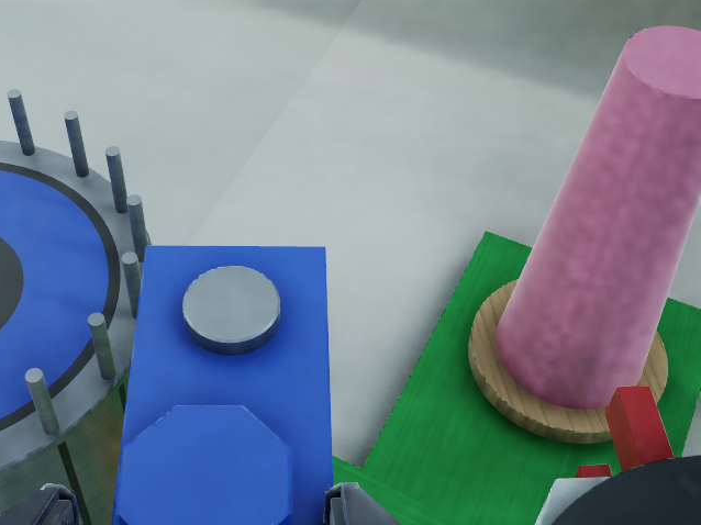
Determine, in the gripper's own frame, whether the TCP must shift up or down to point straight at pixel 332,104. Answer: down
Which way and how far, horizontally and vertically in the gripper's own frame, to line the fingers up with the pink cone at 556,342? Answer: 7.8 centimeters right, 7.1 centimeters down
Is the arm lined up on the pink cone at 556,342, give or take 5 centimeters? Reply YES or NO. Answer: NO
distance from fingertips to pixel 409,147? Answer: 27.9 centimeters
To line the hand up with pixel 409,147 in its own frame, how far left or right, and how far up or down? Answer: 5.5 centimeters right, 6.9 centimeters down
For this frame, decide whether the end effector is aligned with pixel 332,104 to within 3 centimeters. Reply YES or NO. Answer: NO
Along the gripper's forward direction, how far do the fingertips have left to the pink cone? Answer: 13.6 centimeters
